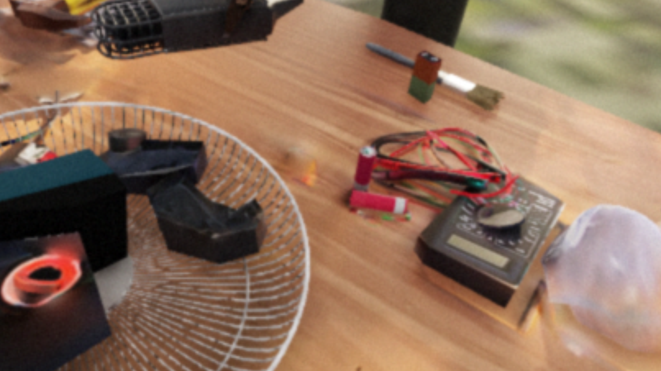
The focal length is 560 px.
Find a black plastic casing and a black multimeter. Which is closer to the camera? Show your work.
Black plastic casing: at (173, 9), depth ≈ 50.5 cm
Black multimeter: at (479, 261), depth ≈ 42.7 cm
Compare the depths: 42.7 < 50.5
Answer: black multimeter
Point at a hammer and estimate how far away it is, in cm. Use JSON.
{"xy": [56, 12], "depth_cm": 67.0}
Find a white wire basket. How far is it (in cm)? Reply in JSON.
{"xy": [109, 276], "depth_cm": 42.5}
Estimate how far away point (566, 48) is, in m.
1.803
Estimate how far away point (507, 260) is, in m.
0.429
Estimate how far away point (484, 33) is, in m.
1.858
